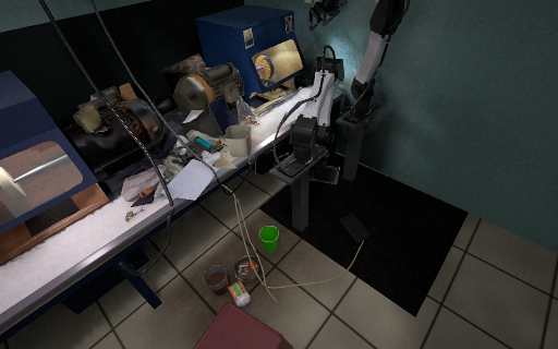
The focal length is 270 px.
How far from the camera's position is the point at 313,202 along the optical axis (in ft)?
4.499

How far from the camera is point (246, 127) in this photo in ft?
3.439

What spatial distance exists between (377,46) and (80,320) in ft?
4.872

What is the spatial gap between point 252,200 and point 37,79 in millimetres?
998

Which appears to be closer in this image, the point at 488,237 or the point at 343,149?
the point at 488,237

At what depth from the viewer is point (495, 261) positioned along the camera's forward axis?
108.8 centimetres

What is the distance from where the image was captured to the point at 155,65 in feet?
4.375

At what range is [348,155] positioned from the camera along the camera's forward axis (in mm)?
1350

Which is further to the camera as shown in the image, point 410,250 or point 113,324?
point 410,250

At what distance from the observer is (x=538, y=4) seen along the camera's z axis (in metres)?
0.781

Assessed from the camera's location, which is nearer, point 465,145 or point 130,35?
point 465,145

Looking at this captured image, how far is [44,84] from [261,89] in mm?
840

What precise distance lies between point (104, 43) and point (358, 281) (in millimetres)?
1427

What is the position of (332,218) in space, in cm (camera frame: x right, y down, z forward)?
(25.6, 21.0, 128.8)

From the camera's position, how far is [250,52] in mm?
1101

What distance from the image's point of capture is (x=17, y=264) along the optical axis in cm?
75.1

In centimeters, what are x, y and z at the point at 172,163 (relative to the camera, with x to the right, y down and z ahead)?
(-38.3, -4.1, 97.7)
